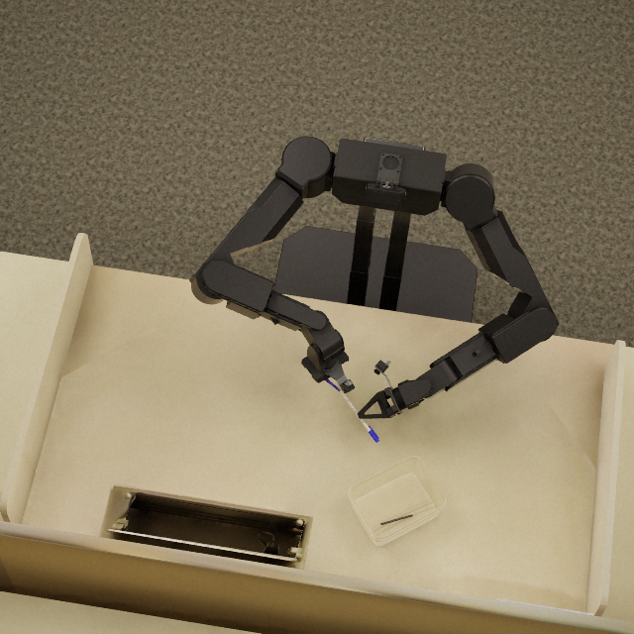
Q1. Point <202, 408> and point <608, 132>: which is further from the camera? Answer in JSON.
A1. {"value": "point <608, 132>"}

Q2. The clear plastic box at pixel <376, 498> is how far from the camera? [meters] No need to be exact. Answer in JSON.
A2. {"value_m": 3.7}

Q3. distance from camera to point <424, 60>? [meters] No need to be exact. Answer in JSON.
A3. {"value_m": 5.3}

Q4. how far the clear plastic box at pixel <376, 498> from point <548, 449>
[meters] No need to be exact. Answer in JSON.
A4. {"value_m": 0.5}

